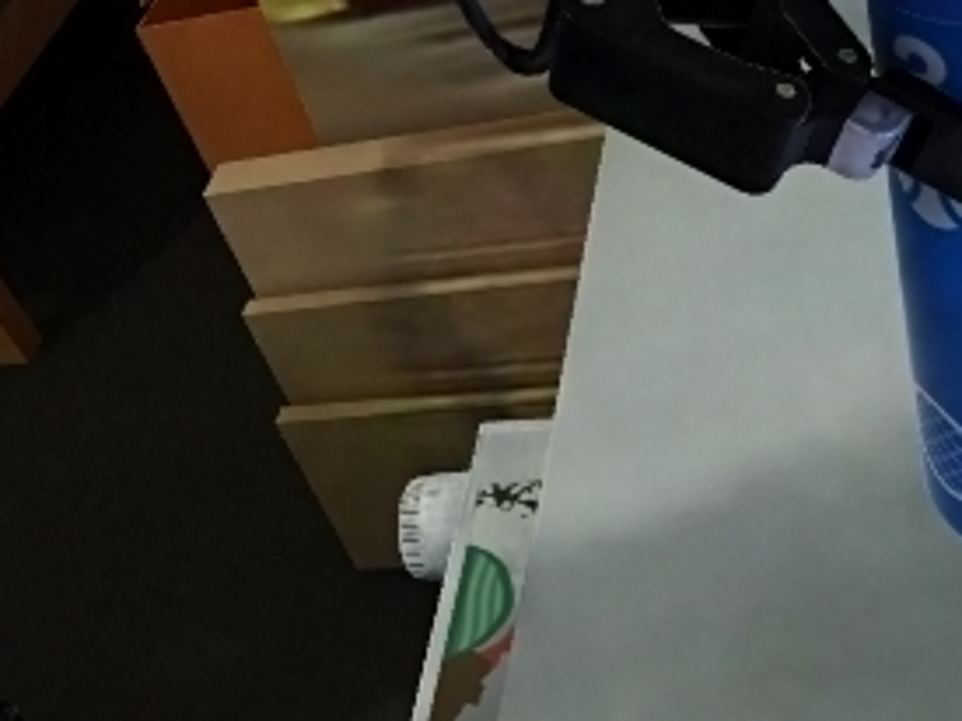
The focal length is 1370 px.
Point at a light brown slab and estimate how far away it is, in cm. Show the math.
Position in the image: (313, 229)
Endpoints: (400, 136), (421, 279)
Span in pixels = sqrt((421 - 400)^2 + (279 - 136)^2) = 145 px
Real span: about 14.6 cm
Distance = focal length * real span / span in pixels = 1370 * 14.6 / 145 = 137.9 cm
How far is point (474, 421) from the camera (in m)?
1.379
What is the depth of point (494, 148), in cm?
122.3
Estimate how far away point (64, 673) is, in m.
1.616
